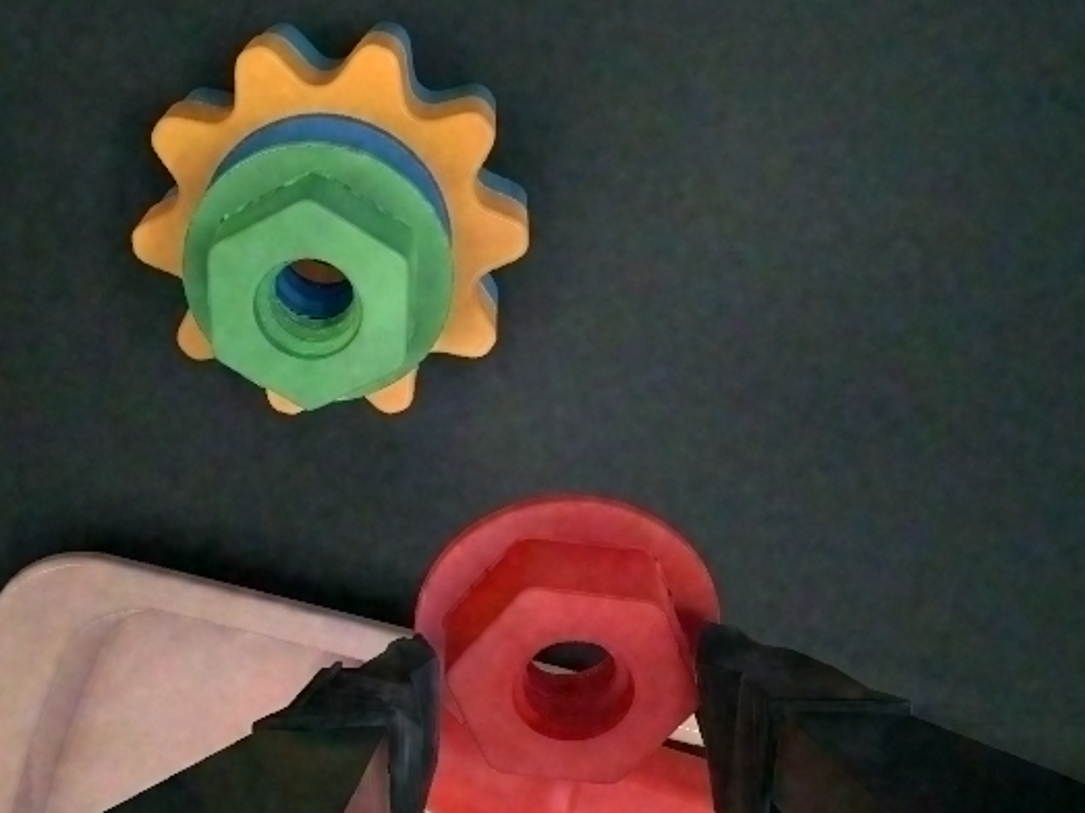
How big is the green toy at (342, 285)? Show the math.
Actual span ≈ 3.4 cm
Opposite edges: (201, 200), (436, 342)
Span in pixels = √((436 − 201)² + (342 − 200)²) = 275 px
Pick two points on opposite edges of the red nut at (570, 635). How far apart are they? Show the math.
Actual span ≈ 3.1 cm
Opposite edges: (469, 526), (666, 738)
Span in pixels = √((666 − 469)² + (738 − 526)²) = 289 px
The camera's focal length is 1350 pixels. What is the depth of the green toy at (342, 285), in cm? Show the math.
Distance from the camera = focal length × actual span / span in pixels = 1350 × 3.4 / 275 = 16.7 cm
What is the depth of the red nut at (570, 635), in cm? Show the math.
Distance from the camera = focal length × actual span / span in pixels = 1350 × 3.1 / 289 = 14.5 cm
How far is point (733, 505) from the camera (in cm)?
22.6
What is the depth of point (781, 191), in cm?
20.0
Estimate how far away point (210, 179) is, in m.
0.181
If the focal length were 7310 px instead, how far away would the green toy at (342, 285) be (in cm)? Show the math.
Distance from the camera = focal length × actual span / span in pixels = 7310 × 3.4 / 275 = 90.4 cm
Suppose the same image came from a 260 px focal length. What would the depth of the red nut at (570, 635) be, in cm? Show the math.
Distance from the camera = focal length × actual span / span in pixels = 260 × 3.1 / 289 = 2.8 cm
